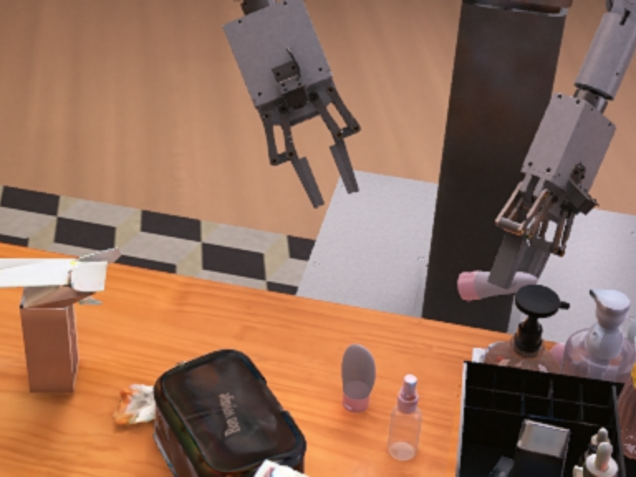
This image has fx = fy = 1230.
**Compute the depth of the brown cardboard box seen at column 60, row 293 in camera coordinates. Answer in centimetres. A rough figure will do.**
130

**Guess how far the black zippered pouch seen at column 206, row 439 is from the lens. Answer in centimetres. A rough figure will do.**
122

**Check if the spot at pixel column 461, row 126 is closer to camera than the small black box seen at column 539, row 441.**
nope

